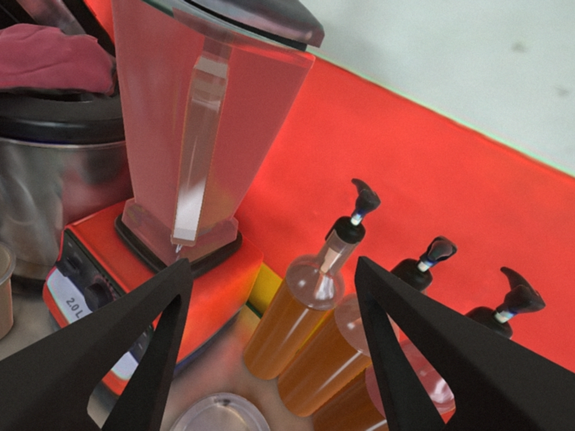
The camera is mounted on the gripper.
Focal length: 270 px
1. Camera distance of the blender jug near (200, 105)? Reply in plain English.
The camera sees the blender jug near (200, 105) at a depth of 141 mm.
2. What's the as-the-crow-flies distance from the spot at pixel (466, 323) to the blender jug near (200, 105)? Reply in plain English.
The direct distance between the spot at pixel (466, 323) and the blender jug near (200, 105) works out to 145 mm.
3. How much more distant than the spot at pixel (412, 304) is the syrup bottle near (309, 300)? Reply in plain English.
Measured from the camera, the syrup bottle near (309, 300) sits behind the spot at pixel (412, 304) by 214 mm.
